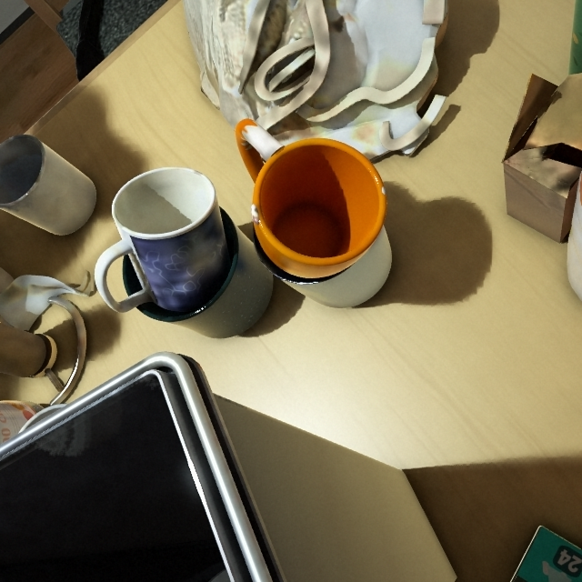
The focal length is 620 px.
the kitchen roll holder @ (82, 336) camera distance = 0.606 m
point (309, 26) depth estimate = 0.495 m
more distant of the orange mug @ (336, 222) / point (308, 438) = The orange mug @ (336, 222)
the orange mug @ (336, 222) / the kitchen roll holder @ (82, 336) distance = 0.289 m
